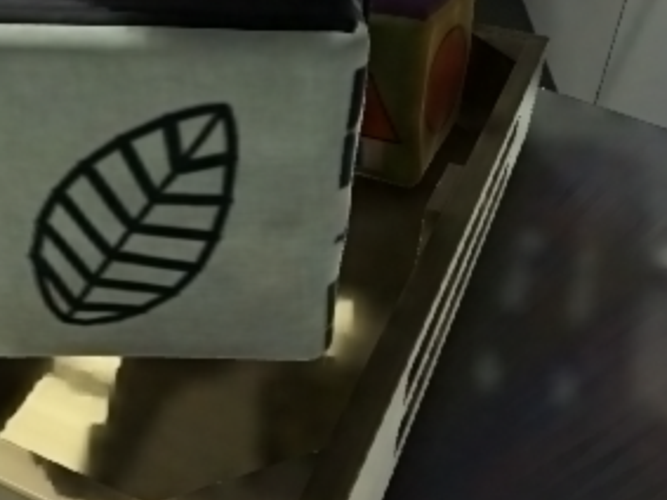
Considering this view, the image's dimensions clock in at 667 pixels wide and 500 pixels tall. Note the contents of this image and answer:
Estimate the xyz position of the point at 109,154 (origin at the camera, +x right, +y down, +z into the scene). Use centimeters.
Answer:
(-3.9, -1.7, 13.2)

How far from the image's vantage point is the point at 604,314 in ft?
0.959

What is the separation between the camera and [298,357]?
0.543 feet

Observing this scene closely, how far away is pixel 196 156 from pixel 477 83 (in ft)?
0.856

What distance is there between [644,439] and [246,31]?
0.623 ft

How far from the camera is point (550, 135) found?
1.313ft

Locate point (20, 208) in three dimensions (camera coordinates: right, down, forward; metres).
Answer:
(-0.058, -0.008, 0.140)

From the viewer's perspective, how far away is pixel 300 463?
0.541 feet

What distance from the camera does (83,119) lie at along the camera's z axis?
12.8 cm

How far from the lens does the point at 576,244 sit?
32.6 cm

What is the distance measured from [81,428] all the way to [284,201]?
12.2cm

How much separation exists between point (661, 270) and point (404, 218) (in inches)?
4.07

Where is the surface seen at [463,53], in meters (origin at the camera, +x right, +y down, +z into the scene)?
(0.058, -0.090, 0.348)

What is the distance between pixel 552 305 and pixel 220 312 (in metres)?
0.173

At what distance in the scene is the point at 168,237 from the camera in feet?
0.470

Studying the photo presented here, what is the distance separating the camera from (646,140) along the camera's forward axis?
404mm

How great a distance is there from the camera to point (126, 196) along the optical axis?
0.451 feet
